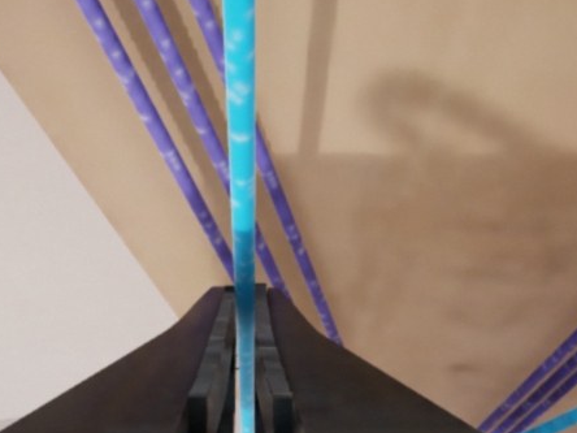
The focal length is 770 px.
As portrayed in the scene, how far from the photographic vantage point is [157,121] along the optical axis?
14.9 centimetres

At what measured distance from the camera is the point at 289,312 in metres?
0.138

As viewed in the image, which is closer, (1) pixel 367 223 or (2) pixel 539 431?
(1) pixel 367 223

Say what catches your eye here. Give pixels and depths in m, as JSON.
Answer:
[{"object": "purple hanger", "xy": [176, 163], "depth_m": 0.158}]

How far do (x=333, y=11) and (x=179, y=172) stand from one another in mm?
46

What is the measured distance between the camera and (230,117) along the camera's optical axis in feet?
0.368

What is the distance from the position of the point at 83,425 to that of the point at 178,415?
0.036ft

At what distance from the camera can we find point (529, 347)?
25.2 cm

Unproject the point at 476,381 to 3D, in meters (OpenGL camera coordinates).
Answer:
(0.066, -0.058, -0.271)

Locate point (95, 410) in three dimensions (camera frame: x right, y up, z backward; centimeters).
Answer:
(-2.3, -2.3, -9.1)

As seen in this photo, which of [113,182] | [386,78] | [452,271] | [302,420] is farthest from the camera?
[452,271]

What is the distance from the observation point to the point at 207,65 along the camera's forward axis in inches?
5.99

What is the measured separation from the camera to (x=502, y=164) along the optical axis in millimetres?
180

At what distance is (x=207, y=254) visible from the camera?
0.203 meters

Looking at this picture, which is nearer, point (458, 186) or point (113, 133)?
point (113, 133)

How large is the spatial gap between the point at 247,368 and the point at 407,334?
75 mm

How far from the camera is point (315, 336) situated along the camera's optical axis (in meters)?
0.122

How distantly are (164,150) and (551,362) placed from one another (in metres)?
0.146
